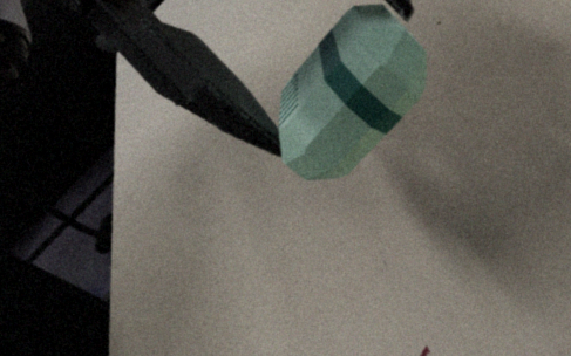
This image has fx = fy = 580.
From the camera, how far is the spot at pixel <240, 268>?
A: 29.8 centimetres
B: 17.9 centimetres
Answer:
A
Give an estimate of the distance between the spot at pixel <297, 255> and the mint green earbud case at pixel <391, 66>.
A: 26.0 centimetres
B: 8.4 centimetres
C: 14.8 centimetres
Answer:
C
If you stretched a string from the spot at pixel <240, 268> straight to the spot at pixel <140, 224>, how long would it be?
A: 14.7 centimetres
B: 27.4 centimetres
Answer:
A
Which is farther out, the mint green earbud case at pixel <391, 66> or the spot at pixel <140, 224>?
A: the spot at pixel <140, 224>
B: the mint green earbud case at pixel <391, 66>
Answer:
A
I'm wondering how far the spot at pixel <149, 121> is from the spot at pixel <142, 132>.
A: 2.8 centimetres
B: 1.3 centimetres
C: 6.0 centimetres
Answer:
B
